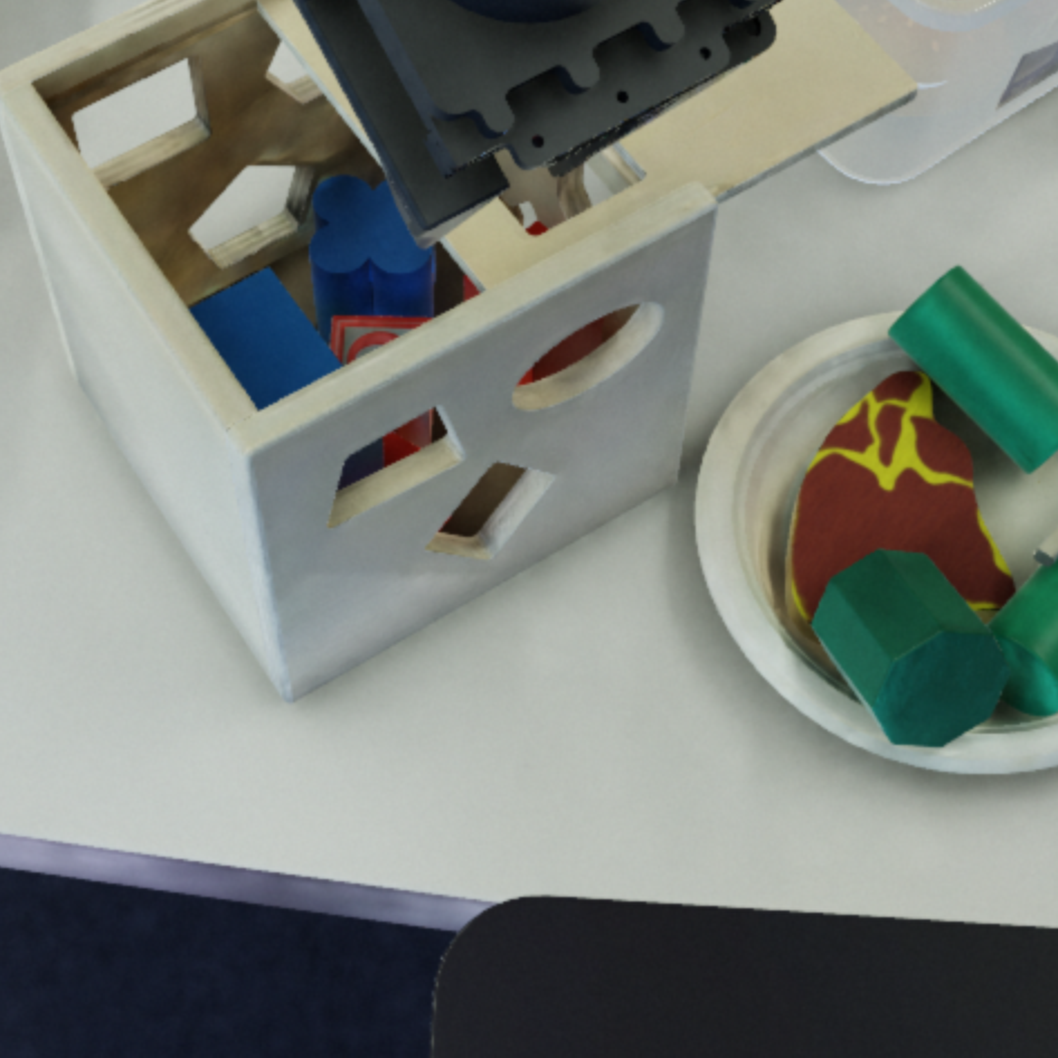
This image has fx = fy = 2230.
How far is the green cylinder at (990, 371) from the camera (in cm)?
64.7
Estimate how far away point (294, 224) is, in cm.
70.1
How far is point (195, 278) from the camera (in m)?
0.69
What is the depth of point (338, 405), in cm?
52.8
